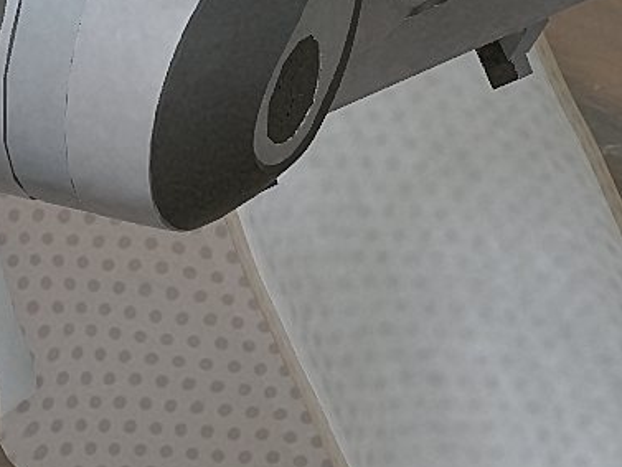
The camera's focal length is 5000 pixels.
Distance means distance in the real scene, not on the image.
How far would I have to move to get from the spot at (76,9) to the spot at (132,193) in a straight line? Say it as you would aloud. Six centimetres
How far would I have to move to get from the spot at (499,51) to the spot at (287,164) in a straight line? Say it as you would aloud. Twenty-two centimetres
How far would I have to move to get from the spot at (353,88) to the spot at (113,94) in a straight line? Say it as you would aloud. Twenty-two centimetres
